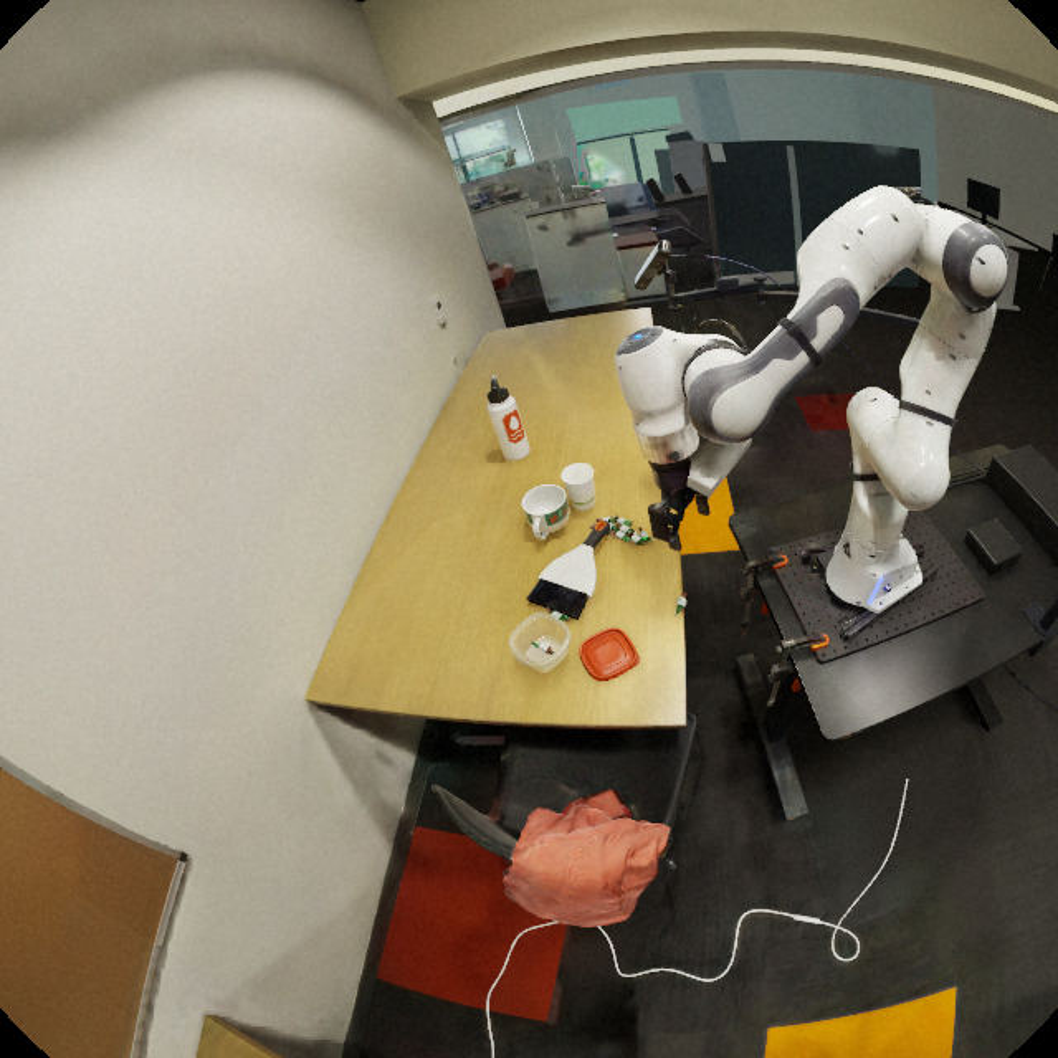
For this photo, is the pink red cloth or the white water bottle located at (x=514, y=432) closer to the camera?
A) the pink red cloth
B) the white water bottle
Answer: A) the pink red cloth
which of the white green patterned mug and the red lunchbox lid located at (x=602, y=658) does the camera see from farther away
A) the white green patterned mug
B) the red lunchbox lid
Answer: A) the white green patterned mug
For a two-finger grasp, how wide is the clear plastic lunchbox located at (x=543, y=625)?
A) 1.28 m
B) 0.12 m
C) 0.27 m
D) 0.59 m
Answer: B) 0.12 m
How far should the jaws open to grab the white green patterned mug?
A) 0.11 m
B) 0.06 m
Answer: A) 0.11 m
